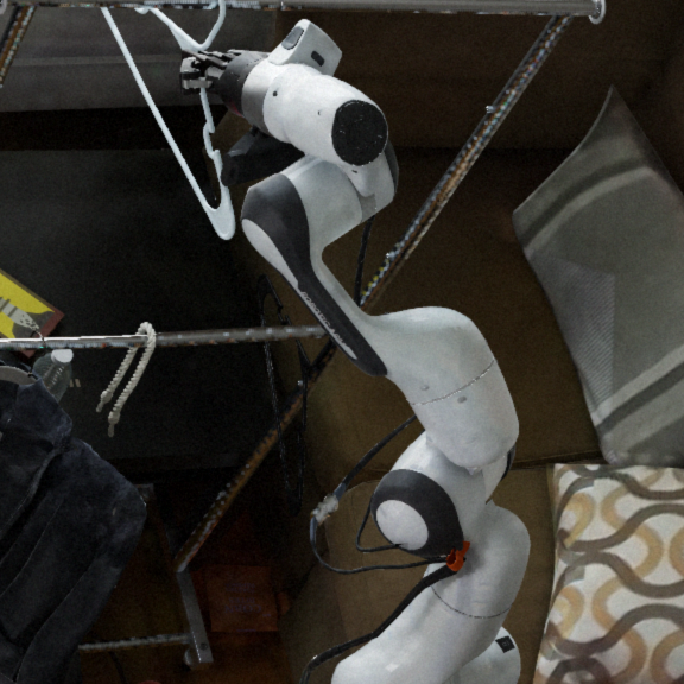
What is the depth value of the spot at x=676, y=11? Tell me briefly.
4.81 m.
What is the depth value of the spot at x=633, y=261? Tell me briefly.
4.64 m.
What is the depth value of the chrome clothes rack at x=429, y=4? Tell me briefly.
3.29 m.
What is the depth value of the spot at x=232, y=539? Tell me briefly.
4.78 m.
What is the depth value of the spot at x=290, y=353? Tell me briefly.
4.52 m.
